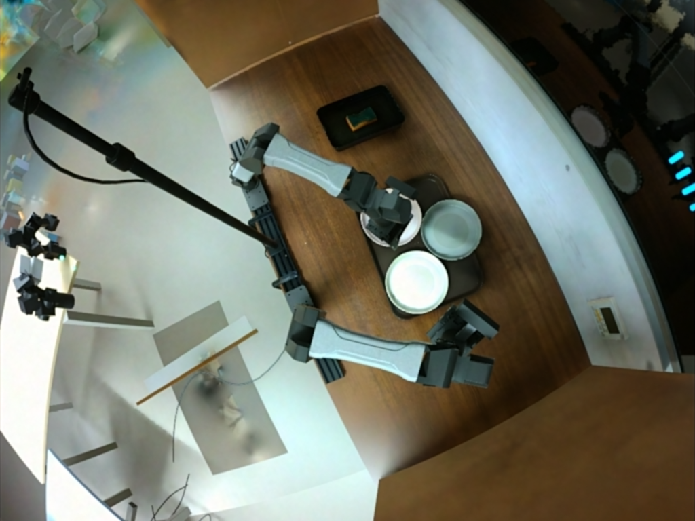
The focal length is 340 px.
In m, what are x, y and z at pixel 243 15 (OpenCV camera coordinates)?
(-0.381, -0.903, 0.975)

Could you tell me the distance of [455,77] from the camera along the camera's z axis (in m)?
0.965

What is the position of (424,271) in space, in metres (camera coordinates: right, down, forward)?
(0.230, 0.033, 0.992)

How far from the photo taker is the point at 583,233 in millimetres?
719

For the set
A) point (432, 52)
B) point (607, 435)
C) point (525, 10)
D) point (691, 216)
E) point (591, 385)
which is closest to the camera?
point (691, 216)

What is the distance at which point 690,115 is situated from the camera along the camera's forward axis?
304 mm

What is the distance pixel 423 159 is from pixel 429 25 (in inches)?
18.64

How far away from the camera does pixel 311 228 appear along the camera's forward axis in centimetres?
106.4

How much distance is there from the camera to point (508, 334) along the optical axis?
0.934 metres

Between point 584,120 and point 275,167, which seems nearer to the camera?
point 584,120

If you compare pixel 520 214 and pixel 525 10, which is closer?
pixel 525 10

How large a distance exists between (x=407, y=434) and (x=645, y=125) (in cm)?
99.5

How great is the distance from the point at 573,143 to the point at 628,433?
649mm

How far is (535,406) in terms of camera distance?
0.854 metres

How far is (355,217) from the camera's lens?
3.457ft

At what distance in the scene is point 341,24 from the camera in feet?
3.912

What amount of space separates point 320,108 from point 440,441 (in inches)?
45.72
